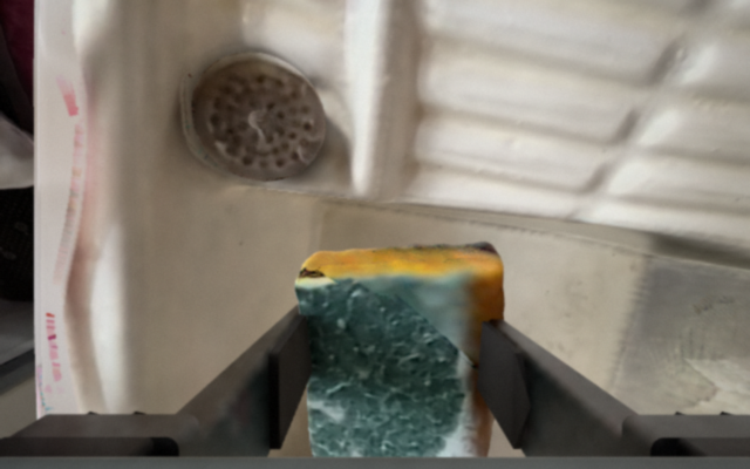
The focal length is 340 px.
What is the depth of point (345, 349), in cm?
13.9
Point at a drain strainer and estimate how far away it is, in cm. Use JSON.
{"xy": [284, 115], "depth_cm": 17.1}
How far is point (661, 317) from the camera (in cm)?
39.4
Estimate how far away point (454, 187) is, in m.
0.219
